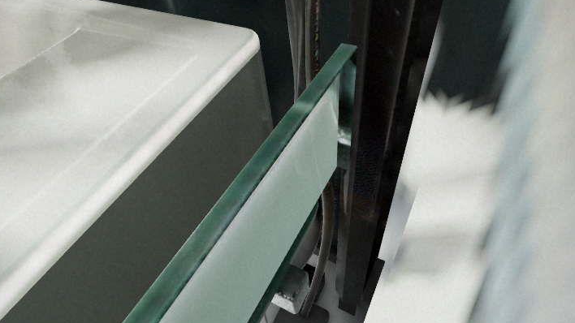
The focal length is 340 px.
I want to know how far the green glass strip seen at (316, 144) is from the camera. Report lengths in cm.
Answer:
roughly 22.1 cm
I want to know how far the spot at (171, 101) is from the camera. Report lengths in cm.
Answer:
roughly 14.3 cm
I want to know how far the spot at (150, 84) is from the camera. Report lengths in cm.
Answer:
roughly 16.0 cm
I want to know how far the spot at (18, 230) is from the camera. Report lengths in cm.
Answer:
roughly 10.6 cm
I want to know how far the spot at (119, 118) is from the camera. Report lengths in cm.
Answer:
roughly 14.4 cm
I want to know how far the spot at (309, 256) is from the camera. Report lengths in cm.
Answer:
roughly 70.7 cm
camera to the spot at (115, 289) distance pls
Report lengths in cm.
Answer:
roughly 13.5 cm
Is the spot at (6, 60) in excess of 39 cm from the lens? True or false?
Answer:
false
